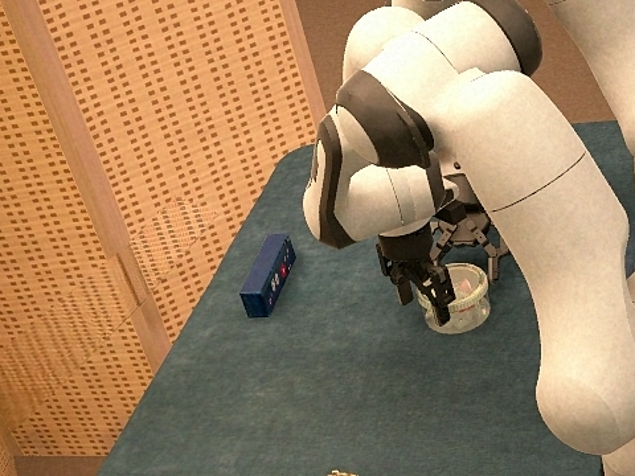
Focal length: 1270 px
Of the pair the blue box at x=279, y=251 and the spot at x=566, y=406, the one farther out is the blue box at x=279, y=251.
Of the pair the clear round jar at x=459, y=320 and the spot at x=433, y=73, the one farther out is the clear round jar at x=459, y=320.
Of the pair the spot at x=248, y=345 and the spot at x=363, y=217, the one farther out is the spot at x=248, y=345.
